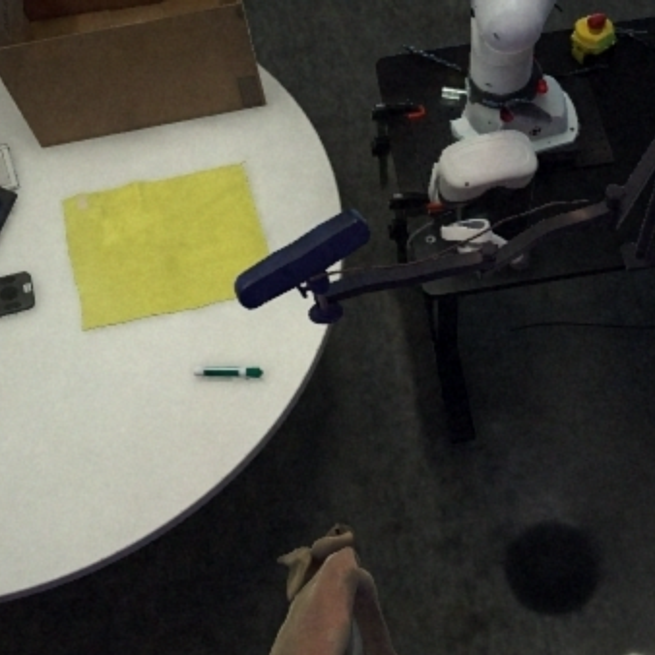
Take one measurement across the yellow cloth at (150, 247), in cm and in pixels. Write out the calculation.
Real size ≈ 36.2 cm
Edge pixels: (72, 263), (261, 226)
Size in the image = √((261 - 72)² + (263 - 226)²) = 193 px
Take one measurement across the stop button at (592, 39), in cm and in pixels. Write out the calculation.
Real size ≈ 9.8 cm
Edge pixels: (592, 15), (592, 65)
Size in the image = 65 - 15 = 50 px
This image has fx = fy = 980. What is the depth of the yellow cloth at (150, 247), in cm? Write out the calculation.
Distance = focal length × real size / size in the image = 980 × 36.2 / 193 = 183.8 cm
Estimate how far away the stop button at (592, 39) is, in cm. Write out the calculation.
Distance = focal length × real size / size in the image = 980 × 9.8 / 50 = 192.1 cm
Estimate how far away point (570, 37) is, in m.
2.003
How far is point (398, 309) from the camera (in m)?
2.650
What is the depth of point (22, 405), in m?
1.716
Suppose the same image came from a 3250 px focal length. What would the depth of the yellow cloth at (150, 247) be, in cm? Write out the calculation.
Distance = focal length × real size / size in the image = 3250 × 36.2 / 193 = 609.6 cm
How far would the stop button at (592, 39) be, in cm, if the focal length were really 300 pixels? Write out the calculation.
Distance = focal length × real size / size in the image = 300 × 9.8 / 50 = 58.8 cm
